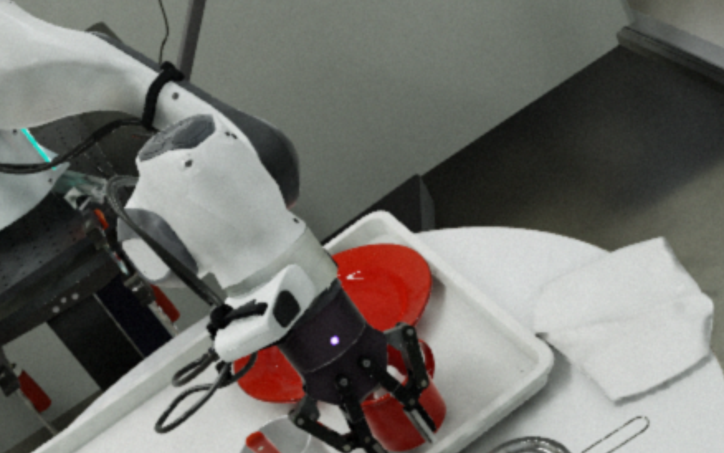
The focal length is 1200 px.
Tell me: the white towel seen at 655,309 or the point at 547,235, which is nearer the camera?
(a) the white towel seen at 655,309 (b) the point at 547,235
(a) the white towel seen at 655,309
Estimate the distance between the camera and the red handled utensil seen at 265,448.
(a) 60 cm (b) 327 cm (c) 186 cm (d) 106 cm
(d) 106 cm
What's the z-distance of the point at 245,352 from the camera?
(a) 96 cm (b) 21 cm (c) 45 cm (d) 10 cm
(a) 96 cm
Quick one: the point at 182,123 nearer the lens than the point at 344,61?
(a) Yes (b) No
(a) Yes
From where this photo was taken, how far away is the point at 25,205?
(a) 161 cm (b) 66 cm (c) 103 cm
(a) 161 cm
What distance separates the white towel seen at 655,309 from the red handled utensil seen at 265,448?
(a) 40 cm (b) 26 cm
(a) 40 cm
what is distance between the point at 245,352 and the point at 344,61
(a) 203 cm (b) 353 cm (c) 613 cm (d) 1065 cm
(a) 203 cm
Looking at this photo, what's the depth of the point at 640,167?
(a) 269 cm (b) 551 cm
(a) 269 cm
